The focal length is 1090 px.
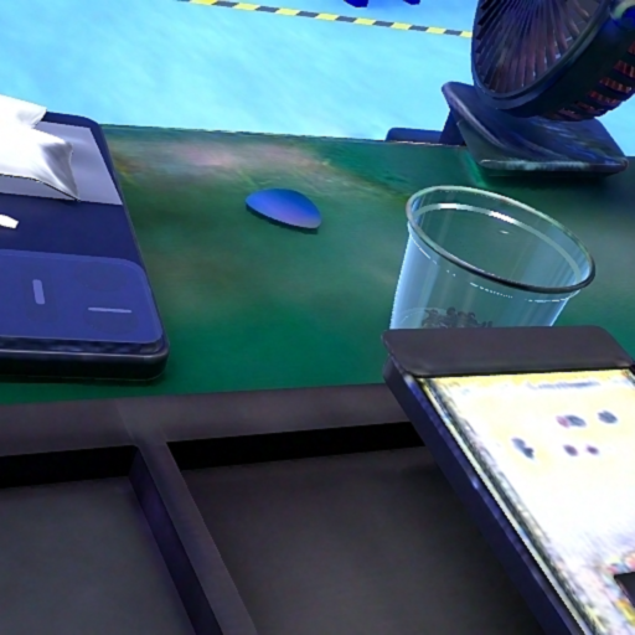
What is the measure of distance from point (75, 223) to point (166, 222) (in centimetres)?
4.5

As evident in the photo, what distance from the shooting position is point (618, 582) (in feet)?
0.735

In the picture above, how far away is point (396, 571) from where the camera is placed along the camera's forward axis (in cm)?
26.0

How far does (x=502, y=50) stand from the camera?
541mm

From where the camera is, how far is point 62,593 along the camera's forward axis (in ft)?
0.746

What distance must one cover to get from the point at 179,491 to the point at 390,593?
5.4 cm

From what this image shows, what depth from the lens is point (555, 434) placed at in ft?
0.850

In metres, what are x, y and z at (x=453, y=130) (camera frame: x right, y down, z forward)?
(0.074, -0.101, 0.590)

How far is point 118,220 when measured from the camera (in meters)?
0.375

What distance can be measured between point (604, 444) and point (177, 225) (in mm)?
196

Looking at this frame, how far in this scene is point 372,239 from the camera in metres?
0.437

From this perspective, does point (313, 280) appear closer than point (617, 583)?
No

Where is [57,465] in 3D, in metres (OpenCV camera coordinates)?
(-0.060, 0.034, 0.251)

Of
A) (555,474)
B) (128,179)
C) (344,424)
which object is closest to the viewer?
(555,474)

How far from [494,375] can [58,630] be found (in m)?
0.120

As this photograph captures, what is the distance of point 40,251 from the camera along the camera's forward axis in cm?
34.5

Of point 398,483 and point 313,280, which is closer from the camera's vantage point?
point 398,483
